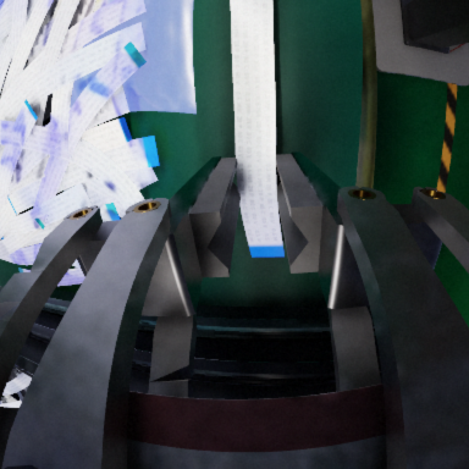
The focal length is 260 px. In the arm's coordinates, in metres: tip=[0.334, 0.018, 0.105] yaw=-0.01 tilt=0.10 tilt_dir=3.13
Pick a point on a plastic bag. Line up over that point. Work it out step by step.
Plastic bag: at (159, 86)
Where the gripper would land: (260, 167)
Error right in the image ≈ -0.049 m
Error up in the image ≈ 0.049 m
Image right, in the arm's axes = (cos(yaw), sin(yaw)) = (cos(-0.01), sin(-0.01)) = (1.000, -0.010)
Image up, in the arm's axes = (-sin(yaw), cos(yaw)) = (0.010, 1.000)
Move = error right × image right + error up × image up = -0.049 × (1.000, -0.010) + 0.049 × (0.010, 1.000) = (-0.049, 0.049) m
New position = tip + move = (0.334, 0.018) + (-0.049, 0.049) = (0.285, 0.067) m
Length of the move = √((-0.049)² + 0.049²) = 0.069 m
Lined up before moving (within 0.02 m)? 0.069 ≥ 0.02, so no
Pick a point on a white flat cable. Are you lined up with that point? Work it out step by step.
White flat cable: at (49, 61)
Where the gripper would land: (260, 167)
Error right in the image ≈ -0.119 m
Error up in the image ≈ 0.083 m
Image right, in the arm's axes = (cos(yaw), sin(yaw)) = (cos(-0.01), sin(-0.01)) = (1.000, -0.010)
Image up, in the arm's axes = (-sin(yaw), cos(yaw)) = (0.010, 1.000)
Move = error right × image right + error up × image up = -0.119 × (1.000, -0.010) + 0.083 × (0.010, 1.000) = (-0.118, 0.084) m
New position = tip + move = (0.334, 0.018) + (-0.118, 0.084) = (0.216, 0.102) m
Length of the move = √((-0.118)² + 0.084²) = 0.145 m
Lined up (within 0.02 m)? 0.145 ≥ 0.02, so no
